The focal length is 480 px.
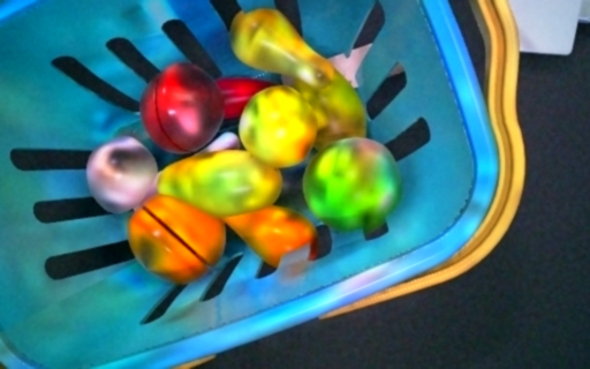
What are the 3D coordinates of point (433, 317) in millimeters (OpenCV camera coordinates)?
(91, 87, 314)

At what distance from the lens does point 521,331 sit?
0.306 meters

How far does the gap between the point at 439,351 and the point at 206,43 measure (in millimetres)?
245

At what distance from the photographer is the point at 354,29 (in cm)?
27.5

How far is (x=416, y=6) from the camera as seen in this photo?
0.651ft

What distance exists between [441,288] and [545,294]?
64 mm

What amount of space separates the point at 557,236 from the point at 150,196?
25.9cm

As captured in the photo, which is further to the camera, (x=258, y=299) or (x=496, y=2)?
(x=258, y=299)

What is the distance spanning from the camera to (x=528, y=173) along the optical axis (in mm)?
309

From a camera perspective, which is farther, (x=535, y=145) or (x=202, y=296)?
(x=535, y=145)

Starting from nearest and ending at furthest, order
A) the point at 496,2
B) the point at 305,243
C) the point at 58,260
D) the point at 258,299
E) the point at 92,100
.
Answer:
1. the point at 496,2
2. the point at 258,299
3. the point at 305,243
4. the point at 92,100
5. the point at 58,260

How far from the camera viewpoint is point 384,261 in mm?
193

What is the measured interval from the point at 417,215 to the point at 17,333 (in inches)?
7.59

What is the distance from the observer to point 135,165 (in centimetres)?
28.4

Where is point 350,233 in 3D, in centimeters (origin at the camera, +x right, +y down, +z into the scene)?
(3.0, 2.6, 25.7)

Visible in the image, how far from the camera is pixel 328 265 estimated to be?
0.219m

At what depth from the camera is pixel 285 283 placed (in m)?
0.221
